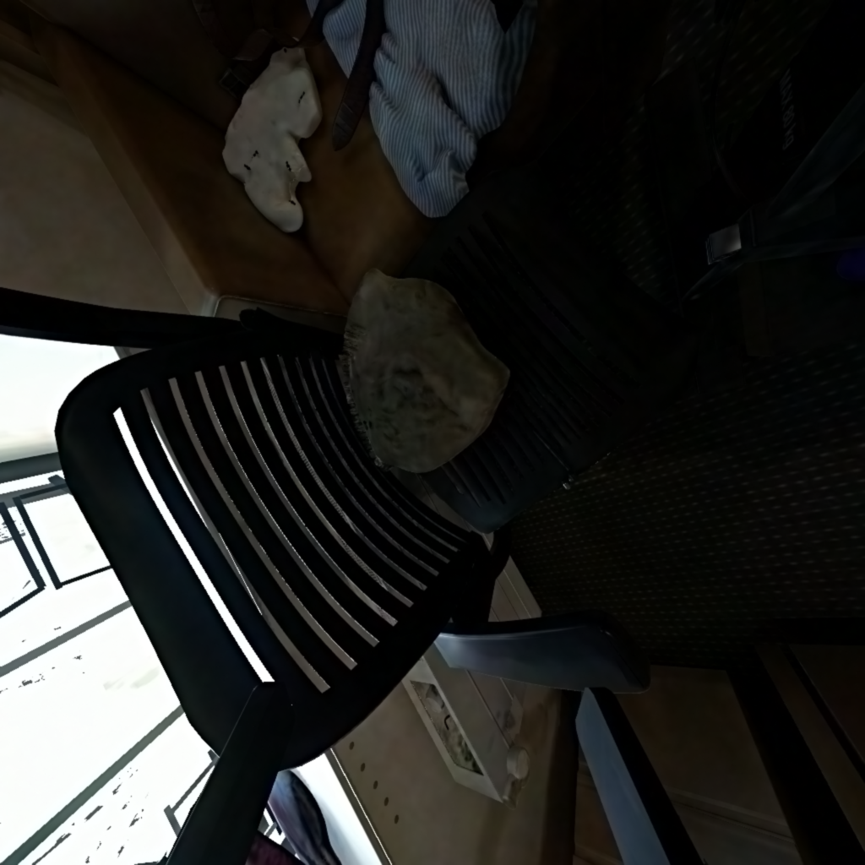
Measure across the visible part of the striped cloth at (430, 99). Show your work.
True span ≈ 20.4 cm
Edges: (369, 90), (507, 112)
Apparent span = √((507 - 369)² + (112 - 90)²) = 140 px
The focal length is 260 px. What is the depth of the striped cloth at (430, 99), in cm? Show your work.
Depth = focal length × true span / apparent span = 260 × 20.4 / 140 = 37.9 cm
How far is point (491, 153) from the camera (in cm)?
43.7
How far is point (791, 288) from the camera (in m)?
0.405
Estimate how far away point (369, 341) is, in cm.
42.7
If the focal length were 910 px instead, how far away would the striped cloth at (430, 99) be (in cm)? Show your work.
Depth = focal length × true span / apparent span = 910 × 20.4 / 140 = 132.6 cm
